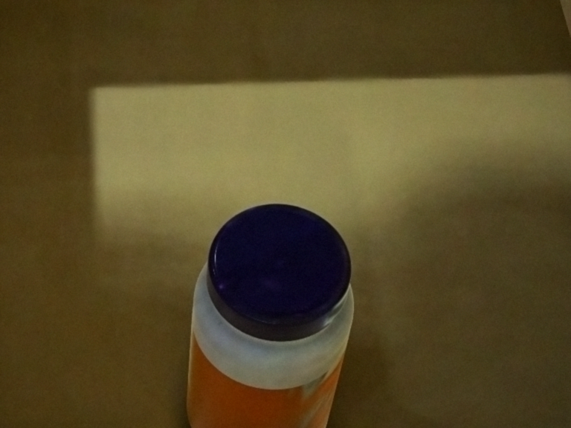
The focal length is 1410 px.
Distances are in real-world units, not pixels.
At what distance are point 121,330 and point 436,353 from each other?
118 millimetres

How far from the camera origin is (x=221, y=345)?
0.431 meters

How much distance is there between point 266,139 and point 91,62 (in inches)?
3.23

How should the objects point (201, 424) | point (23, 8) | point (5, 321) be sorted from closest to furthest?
point (201, 424) < point (5, 321) < point (23, 8)

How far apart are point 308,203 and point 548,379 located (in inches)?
4.56

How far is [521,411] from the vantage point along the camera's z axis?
1.699 ft

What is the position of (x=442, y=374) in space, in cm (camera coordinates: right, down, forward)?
(5.8, 5.9, 52.4)

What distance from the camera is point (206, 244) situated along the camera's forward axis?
1.793 feet

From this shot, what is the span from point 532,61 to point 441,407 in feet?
0.577

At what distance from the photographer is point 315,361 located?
0.433 metres

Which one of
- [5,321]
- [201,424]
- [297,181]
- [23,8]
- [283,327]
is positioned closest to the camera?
[283,327]

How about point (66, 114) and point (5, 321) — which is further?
point (66, 114)

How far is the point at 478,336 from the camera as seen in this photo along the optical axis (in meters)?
0.534

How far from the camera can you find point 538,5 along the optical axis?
63.2 cm

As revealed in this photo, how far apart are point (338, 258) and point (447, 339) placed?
0.119m

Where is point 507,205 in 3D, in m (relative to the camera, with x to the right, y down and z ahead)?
(0.090, -0.003, 0.569)

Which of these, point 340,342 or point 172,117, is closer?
point 340,342

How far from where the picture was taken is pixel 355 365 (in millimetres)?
522

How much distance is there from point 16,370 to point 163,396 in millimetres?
54

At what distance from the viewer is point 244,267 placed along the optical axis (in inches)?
16.63

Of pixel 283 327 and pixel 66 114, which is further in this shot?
pixel 66 114

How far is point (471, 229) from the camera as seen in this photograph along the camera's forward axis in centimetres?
56.1

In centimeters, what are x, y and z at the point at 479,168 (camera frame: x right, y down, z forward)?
(8.0, -1.9, 57.8)
